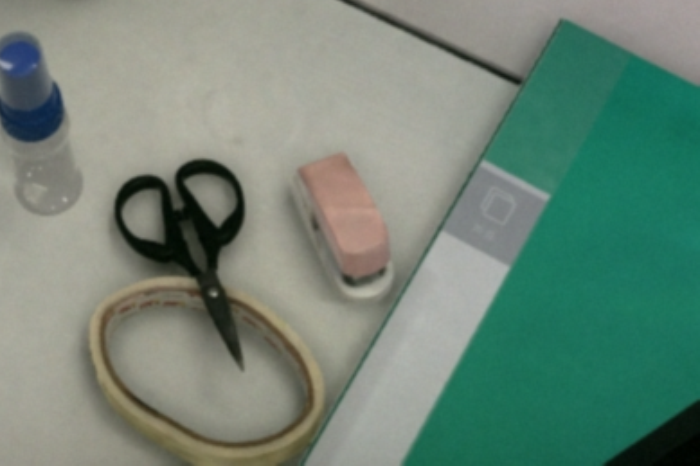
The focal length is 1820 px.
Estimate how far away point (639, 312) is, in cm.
79.0
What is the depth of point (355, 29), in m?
0.881
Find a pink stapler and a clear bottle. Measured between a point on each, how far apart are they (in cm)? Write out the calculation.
Pink stapler: at (335, 204), depth ≈ 79.8 cm
Clear bottle: at (42, 179), depth ≈ 80.5 cm
Offset across the image ≈ 13.0 cm
Depth offset = 80.5 − 79.8 = 0.7 cm
Straight-line distance = √(offset across the image² + depth offset²) = √(13.0² + 0.7²) = 13.0 cm
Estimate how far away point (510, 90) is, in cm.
86.4
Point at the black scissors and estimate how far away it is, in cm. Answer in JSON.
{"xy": [215, 303], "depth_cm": 78.6}
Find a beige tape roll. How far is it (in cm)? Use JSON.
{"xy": [303, 432], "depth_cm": 76.7}
